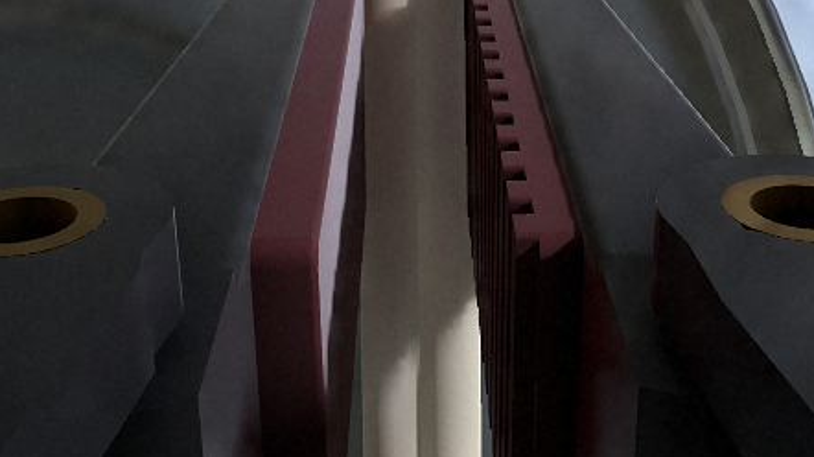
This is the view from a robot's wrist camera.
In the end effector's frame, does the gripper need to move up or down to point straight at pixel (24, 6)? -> down
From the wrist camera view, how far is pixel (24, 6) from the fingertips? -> 22.7 centimeters
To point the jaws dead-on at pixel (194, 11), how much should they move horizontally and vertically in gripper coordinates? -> 5.7 centimeters to the left, 5.0 centimeters down
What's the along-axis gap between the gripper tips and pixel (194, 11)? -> 20.3 centimeters
